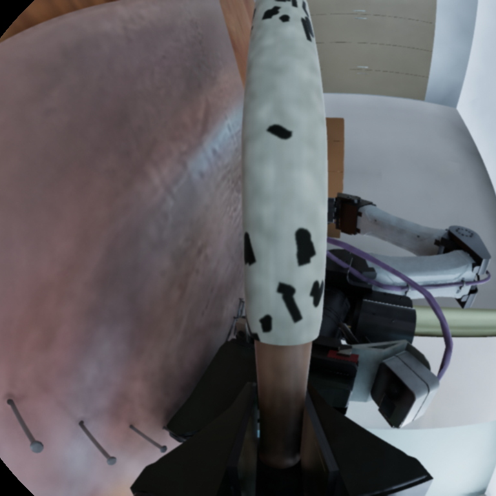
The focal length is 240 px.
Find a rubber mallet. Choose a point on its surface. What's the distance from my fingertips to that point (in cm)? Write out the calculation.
Where the fingertips would meet: pixel (278, 402), depth ≈ 10.5 cm
Rubber mallet: pixel (282, 121), depth ≈ 6.4 cm
Ahead = object depth - fingertip depth = 6.4 - 10.5 = -4.1 cm
Right of the fingertips ≈ 0.0 cm
Down from the fingertips ≈ -11.8 cm
Straight-line distance = √(ahead² + right² + down²) = √((-4.1)² + 0.0² + (-11.8)²) = 12.5 cm
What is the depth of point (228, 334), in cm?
20.3
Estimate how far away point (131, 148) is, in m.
0.088
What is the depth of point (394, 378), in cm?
12.1
